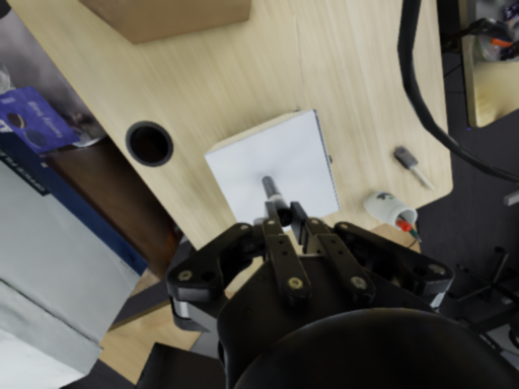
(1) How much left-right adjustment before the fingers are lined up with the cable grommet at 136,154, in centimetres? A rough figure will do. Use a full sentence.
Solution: With respect to the gripper tips, the lateral displacement of the cable grommet at 136,154 is 26 cm left.
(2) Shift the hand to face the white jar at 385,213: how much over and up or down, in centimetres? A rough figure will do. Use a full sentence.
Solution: Getting the TCP in line with the white jar at 385,213 takes 27 cm right and 11 cm down.
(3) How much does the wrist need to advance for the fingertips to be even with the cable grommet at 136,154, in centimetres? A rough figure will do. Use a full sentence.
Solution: Looking down the gripper's axis, the fingertips are behind the cable grommet at 136,154 by 27 cm.
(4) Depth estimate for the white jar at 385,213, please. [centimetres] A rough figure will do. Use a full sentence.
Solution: From the viewpoint of this photo, the white jar at 385,213 is 43 cm away.
